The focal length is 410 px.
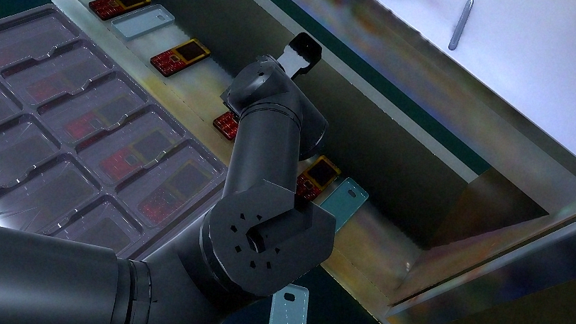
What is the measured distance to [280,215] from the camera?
0.329 meters

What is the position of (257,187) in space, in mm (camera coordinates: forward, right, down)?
(325, -24, 20)

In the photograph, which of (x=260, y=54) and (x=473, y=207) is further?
(x=260, y=54)

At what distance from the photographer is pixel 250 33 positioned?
3.369ft

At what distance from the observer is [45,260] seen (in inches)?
8.76

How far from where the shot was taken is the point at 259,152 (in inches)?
16.30

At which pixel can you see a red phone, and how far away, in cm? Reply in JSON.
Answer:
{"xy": [179, 57], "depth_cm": 88.4}

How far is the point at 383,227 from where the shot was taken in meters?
0.836

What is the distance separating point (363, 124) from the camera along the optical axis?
0.983 metres

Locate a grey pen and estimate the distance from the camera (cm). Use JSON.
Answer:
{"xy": [465, 13], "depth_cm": 52.4}

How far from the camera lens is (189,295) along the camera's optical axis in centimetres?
27.2

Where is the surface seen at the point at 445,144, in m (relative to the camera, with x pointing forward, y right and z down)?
(1.045, 0.389, -0.042)

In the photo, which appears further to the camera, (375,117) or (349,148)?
(375,117)

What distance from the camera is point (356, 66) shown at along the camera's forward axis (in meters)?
1.099

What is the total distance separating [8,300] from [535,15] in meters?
0.696

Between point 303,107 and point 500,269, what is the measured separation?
12.33 inches

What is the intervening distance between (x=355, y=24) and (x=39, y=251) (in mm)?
435

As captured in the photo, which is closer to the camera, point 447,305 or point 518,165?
point 518,165

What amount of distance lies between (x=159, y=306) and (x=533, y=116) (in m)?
0.426
